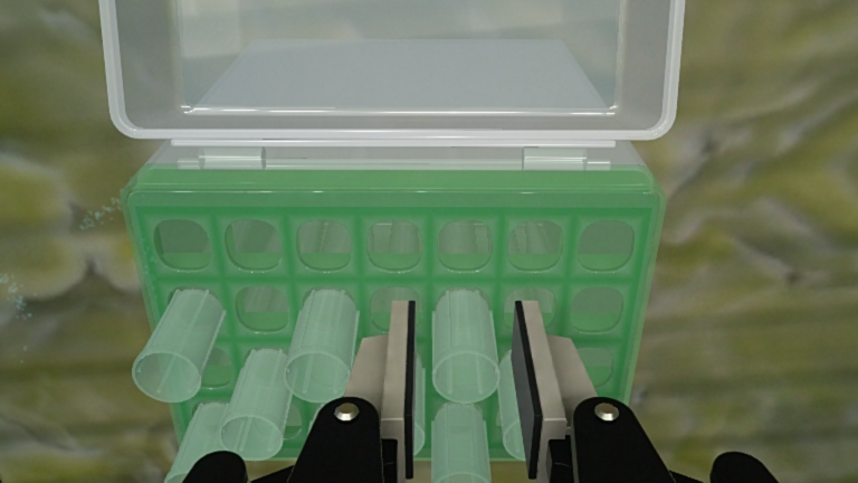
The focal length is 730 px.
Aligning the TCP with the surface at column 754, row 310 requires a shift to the right.
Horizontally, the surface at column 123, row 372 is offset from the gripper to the left.
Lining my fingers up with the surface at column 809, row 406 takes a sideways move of 0.186m to the right.
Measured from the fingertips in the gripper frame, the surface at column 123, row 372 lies 0.159m to the left, 0.140m down and 0.146m forward.
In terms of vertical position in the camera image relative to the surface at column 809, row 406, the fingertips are further up.
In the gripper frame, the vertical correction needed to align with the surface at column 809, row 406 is 0.162m down.
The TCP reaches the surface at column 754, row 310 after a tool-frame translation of 0.144m to the right, 0.102m down and 0.146m forward.
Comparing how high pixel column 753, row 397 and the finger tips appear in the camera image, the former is lower.
